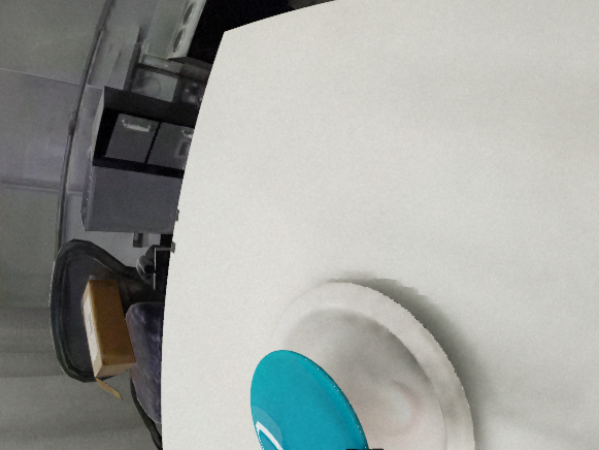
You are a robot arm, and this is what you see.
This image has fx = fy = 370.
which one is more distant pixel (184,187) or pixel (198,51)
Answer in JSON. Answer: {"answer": "pixel (198,51)"}
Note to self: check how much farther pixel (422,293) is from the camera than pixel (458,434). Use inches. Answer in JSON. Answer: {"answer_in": 1.8}
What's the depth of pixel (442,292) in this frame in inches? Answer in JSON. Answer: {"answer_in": 7.3}
